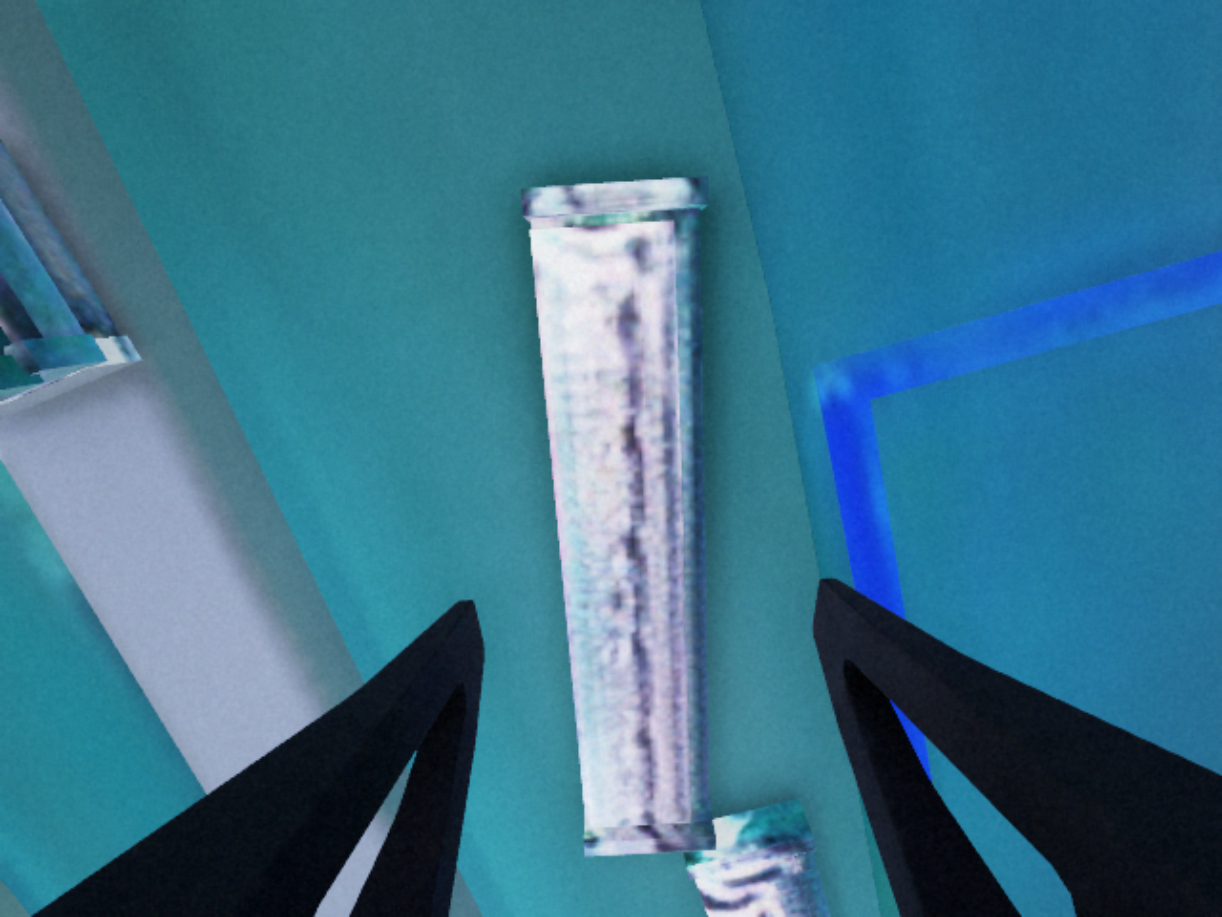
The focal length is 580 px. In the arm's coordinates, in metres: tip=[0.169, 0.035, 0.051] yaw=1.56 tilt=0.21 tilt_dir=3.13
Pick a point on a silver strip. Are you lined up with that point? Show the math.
Silver strip: at (631, 518)
Where the gripper would land: (638, 538)
Gap right in the image ~ -0.001 m
Gap up in the image ~ 0.006 m
Image right, in the arm's axes = (cos(yaw), sin(yaw)) = (cos(1.56), sin(1.56)) = (0.011, 1.000)
Image up, in the arm's axes = (-sin(yaw), cos(yaw)) = (-1.000, 0.011)
Move = gap right * image right + gap up * image up = -0.001 * (0.011, 1.000) + 0.006 * (-1.000, 0.011) = (-0.006, -0.001) m
Target = tip + move = (0.169, 0.035) + (-0.006, -0.001) = (0.163, 0.034) m
Length of the move = sqrt((-0.006)**2 + (-0.001)**2) = 0.006 m
Lined up (within 0.02 m)? 0.006 < 0.02, so yes
